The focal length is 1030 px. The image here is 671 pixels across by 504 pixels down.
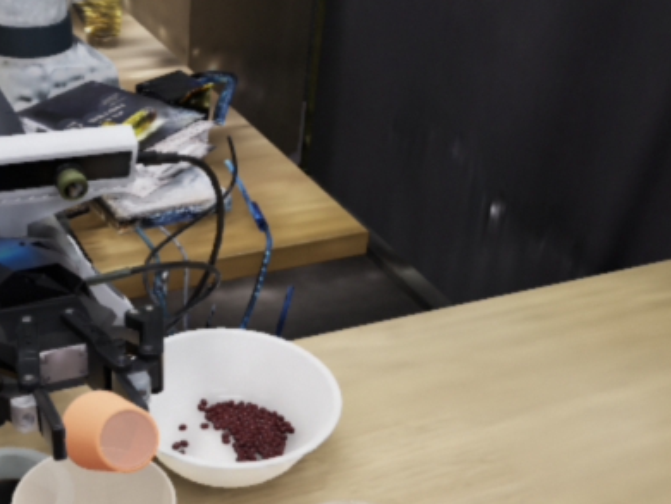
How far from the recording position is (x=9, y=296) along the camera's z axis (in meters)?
0.588

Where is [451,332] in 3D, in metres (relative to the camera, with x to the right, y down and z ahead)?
(0.100, 0.071, 0.904)

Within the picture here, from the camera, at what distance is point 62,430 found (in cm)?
49.4

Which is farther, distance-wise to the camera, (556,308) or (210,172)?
(556,308)

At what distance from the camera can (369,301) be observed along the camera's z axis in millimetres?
2344

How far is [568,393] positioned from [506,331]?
0.092m

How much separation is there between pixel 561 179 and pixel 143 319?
4.731 ft

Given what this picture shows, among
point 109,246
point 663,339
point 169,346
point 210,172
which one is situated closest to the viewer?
point 210,172

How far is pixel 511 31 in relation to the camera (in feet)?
6.530

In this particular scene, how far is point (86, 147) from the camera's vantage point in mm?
610

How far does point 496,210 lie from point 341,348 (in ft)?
4.233

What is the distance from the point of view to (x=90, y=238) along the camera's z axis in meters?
1.141

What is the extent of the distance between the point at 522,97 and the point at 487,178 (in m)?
0.195

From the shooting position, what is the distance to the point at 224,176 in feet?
4.304

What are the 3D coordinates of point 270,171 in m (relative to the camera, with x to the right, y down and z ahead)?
(-0.084, -0.104, 1.339)

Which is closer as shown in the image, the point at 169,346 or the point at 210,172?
the point at 210,172

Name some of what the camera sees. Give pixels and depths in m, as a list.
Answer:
- orange cup (126, 430): 0.468 m
- white bowl (224, 367): 0.780 m

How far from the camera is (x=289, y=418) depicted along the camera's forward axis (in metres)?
0.759
